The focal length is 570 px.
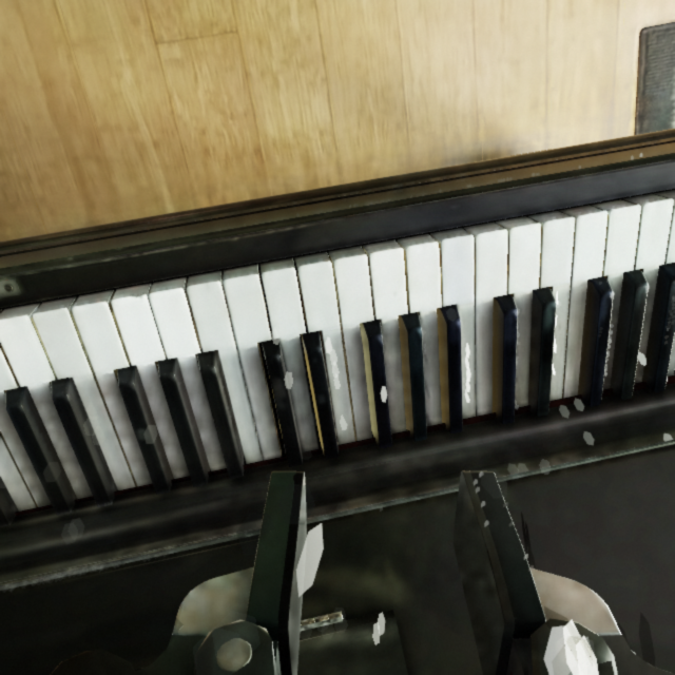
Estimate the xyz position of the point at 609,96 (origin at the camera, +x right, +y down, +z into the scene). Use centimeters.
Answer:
(52.5, -46.6, 111.1)

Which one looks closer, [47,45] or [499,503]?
[499,503]

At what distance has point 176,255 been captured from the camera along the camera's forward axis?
373 millimetres

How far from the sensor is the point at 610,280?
0.409 m

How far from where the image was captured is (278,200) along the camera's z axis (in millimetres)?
423

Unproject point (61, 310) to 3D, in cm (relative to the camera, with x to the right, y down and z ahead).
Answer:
(-17.0, -1.7, 35.4)

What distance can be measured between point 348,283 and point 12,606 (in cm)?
28.6

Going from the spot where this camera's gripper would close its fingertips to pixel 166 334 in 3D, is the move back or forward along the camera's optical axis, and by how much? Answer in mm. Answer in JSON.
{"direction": "forward", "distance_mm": 243}

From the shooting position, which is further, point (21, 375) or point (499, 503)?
point (21, 375)

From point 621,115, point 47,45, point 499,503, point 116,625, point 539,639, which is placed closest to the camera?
point 539,639

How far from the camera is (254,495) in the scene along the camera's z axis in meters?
0.409

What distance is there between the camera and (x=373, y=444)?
436 mm

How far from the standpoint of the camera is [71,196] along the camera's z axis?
3.385ft

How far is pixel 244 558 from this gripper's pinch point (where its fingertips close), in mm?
260

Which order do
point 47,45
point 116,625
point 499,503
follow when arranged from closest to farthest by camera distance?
point 499,503, point 116,625, point 47,45

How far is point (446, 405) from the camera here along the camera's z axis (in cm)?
42.9

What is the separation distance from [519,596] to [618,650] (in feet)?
0.052

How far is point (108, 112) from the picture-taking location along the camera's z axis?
987 mm

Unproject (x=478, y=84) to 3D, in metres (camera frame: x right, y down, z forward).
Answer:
(0.261, -0.468, 1.064)

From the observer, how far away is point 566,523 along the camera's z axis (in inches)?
14.58

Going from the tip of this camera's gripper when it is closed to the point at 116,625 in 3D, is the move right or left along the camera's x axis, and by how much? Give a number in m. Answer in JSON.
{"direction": "left", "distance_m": 0.142}

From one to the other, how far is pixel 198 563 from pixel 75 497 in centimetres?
12.4

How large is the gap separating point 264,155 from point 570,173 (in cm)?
75.5

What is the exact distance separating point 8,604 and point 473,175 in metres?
0.415

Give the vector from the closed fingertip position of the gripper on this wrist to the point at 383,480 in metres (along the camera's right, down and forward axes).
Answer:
(0.023, 0.064, 0.280)

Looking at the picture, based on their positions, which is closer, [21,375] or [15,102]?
[21,375]

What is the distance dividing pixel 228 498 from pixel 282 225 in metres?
0.195
